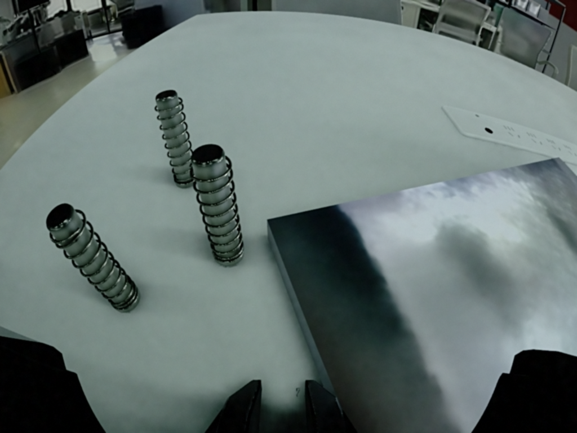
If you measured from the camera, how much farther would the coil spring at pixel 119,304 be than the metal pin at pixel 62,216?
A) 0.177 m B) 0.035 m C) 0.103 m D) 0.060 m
B)
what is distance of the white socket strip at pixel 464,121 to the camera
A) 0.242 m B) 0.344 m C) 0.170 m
A)
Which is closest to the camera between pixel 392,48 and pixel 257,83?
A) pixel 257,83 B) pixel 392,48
A)
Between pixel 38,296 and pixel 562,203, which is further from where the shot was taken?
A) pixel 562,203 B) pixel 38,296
A)
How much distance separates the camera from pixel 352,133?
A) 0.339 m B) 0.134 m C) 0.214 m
C)
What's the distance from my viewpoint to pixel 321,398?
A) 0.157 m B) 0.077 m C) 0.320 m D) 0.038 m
B)
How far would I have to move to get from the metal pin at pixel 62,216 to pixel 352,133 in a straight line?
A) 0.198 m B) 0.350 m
A)
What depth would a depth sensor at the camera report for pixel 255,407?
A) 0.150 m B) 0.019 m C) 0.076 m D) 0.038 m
C)
